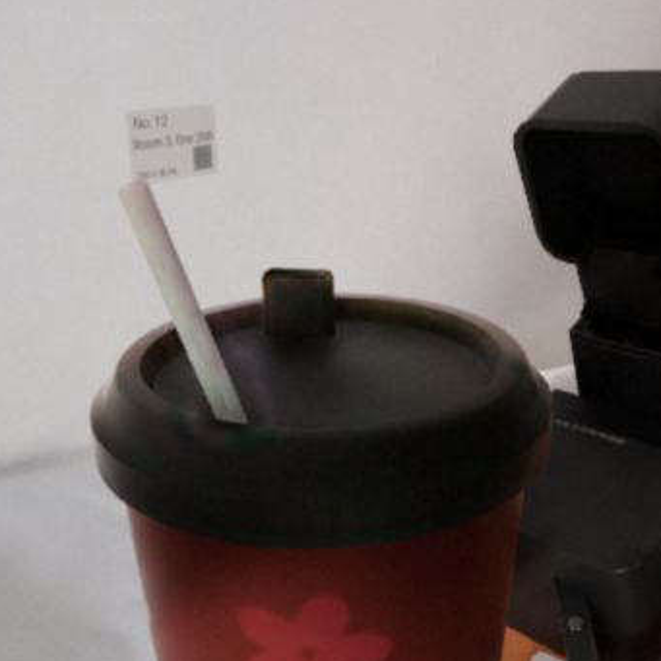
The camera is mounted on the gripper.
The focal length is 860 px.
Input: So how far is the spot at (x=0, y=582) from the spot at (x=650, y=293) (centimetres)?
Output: 37.7 centimetres
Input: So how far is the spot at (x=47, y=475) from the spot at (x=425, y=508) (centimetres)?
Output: 46.7 centimetres
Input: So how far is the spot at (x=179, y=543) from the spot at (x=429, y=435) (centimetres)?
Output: 4.8 centimetres
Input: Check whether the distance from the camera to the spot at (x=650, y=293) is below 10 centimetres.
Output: no
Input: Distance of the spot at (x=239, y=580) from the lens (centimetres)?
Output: 14.4 centimetres
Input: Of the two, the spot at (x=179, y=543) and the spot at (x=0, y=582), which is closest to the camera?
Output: the spot at (x=179, y=543)
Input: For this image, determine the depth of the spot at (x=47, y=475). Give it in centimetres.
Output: 55.3 centimetres
